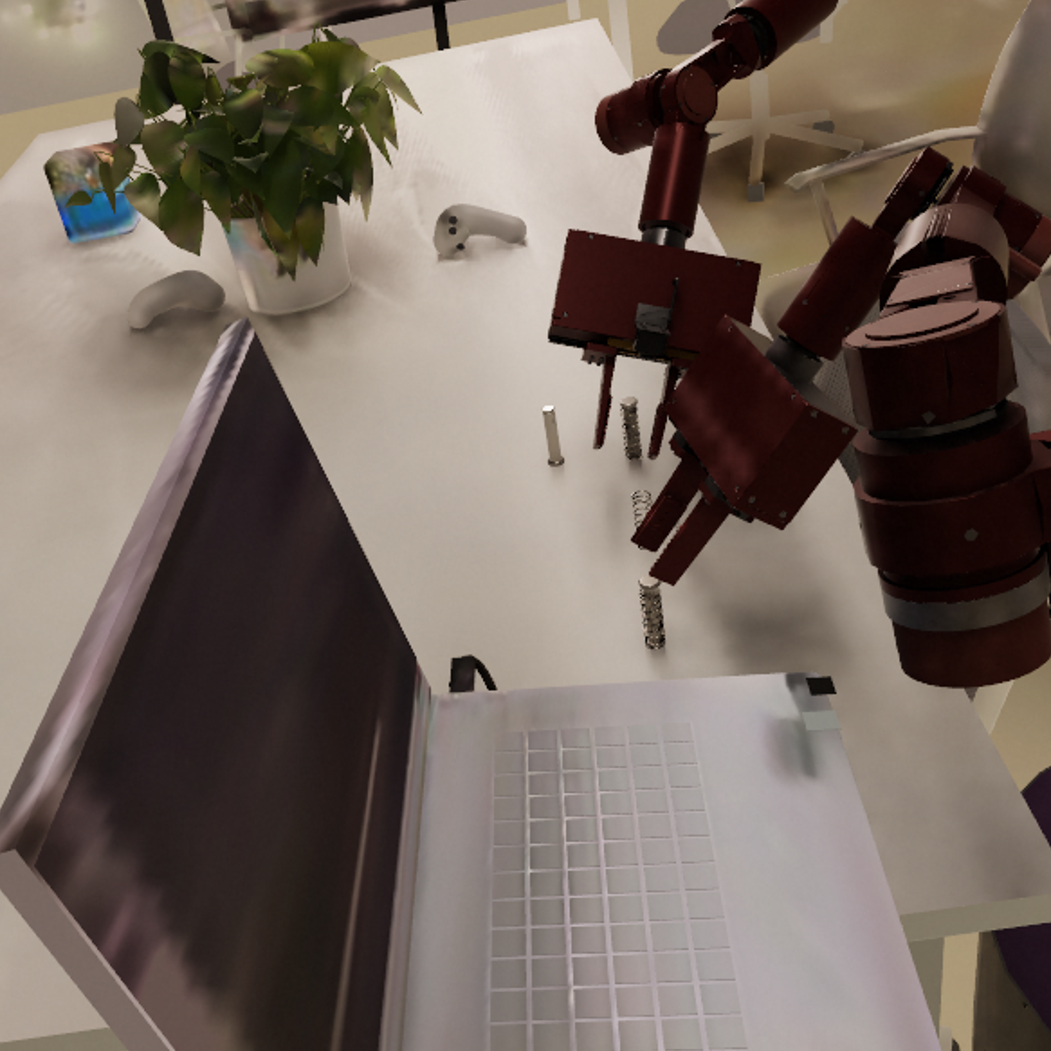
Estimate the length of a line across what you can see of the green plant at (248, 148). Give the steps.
Real span ≈ 32.6 cm
Opposite edges: (135, 96), (369, 205)
Span in pixels = √((369 - 135)² + (205 - 96)²) = 258 px
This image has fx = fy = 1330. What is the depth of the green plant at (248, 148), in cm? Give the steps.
Depth = focal length × real span / span in pixels = 1330 × 32.6 / 258 = 168.1 cm
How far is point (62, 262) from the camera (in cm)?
209.7
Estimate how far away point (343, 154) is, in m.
1.60
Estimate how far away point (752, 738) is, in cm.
71.9
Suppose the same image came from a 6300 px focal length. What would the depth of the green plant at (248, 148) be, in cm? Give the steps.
Depth = focal length × real span / span in pixels = 6300 × 32.6 / 258 = 796.0 cm
